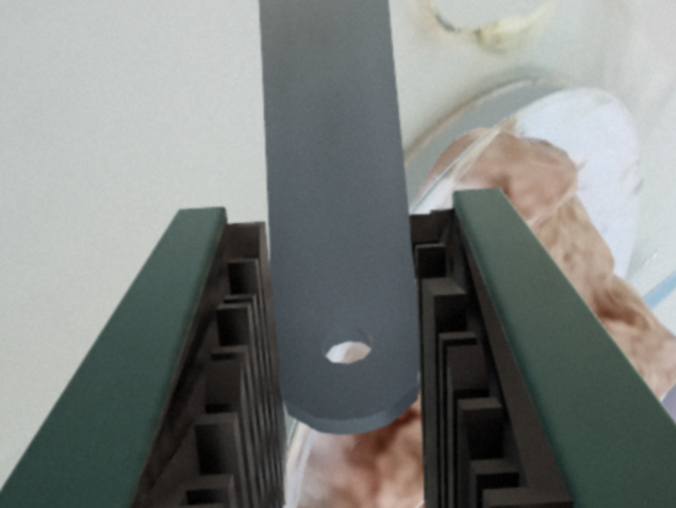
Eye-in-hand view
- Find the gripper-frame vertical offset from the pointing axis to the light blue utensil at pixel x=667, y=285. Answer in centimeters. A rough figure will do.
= down: 15
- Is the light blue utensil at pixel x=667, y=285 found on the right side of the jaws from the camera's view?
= yes
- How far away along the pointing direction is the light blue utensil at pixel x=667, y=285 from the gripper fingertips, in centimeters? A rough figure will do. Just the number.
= 37
